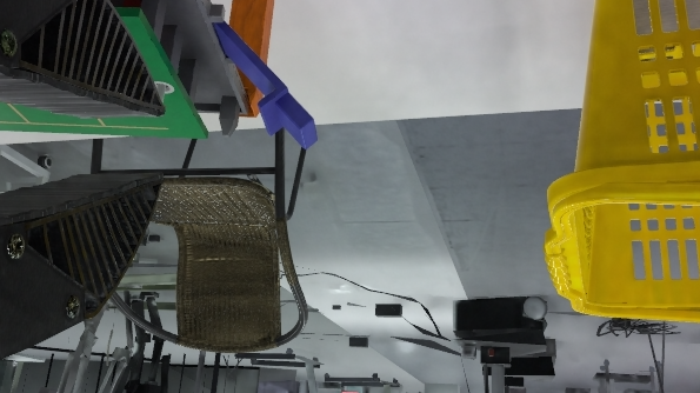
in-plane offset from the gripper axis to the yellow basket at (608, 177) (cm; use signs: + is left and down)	-16.4, 1.4
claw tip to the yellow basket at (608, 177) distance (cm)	20.2
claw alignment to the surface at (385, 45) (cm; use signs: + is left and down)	-5.2, -7.7
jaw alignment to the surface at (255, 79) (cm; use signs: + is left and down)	-1.6, -2.7
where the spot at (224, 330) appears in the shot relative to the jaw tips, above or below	below
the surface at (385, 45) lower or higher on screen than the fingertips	higher
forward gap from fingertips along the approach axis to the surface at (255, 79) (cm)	9.5
